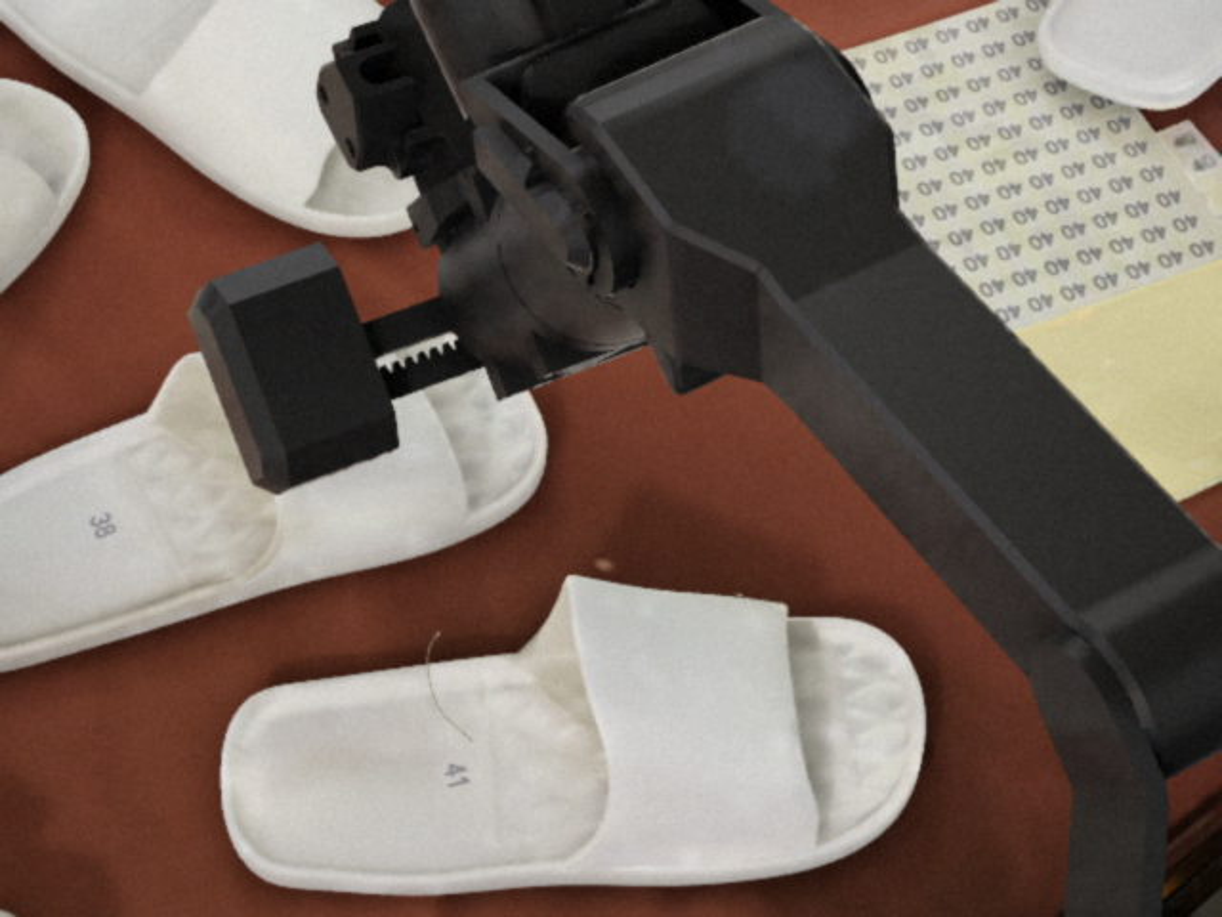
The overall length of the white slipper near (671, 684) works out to 24.3 centimeters.
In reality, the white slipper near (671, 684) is 10.5 centimeters wide.
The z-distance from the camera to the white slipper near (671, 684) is 118.7 centimeters.
